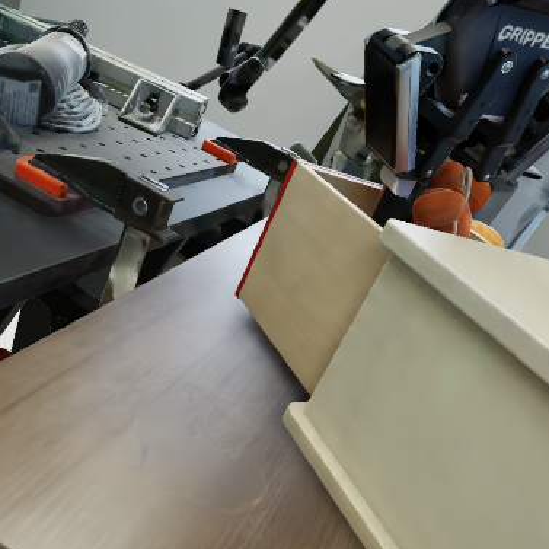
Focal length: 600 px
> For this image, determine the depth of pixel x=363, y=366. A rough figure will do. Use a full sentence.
The distance from the camera to pixel x=363, y=366 comes out to 0.26 m.
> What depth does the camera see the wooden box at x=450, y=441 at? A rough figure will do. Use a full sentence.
Along the camera's viewing axis, the wooden box at x=450, y=441 is 0.22 m out.
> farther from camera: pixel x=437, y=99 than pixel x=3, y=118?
No
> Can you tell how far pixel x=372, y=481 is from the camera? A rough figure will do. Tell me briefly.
Pixel x=372, y=481 lies at roughly 0.25 m from the camera.
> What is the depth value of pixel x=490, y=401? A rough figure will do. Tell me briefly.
Pixel x=490, y=401 is at a depth of 0.21 m.
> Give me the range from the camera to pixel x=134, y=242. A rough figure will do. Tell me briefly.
The distance between the lens and pixel x=134, y=242 is 0.37 m.
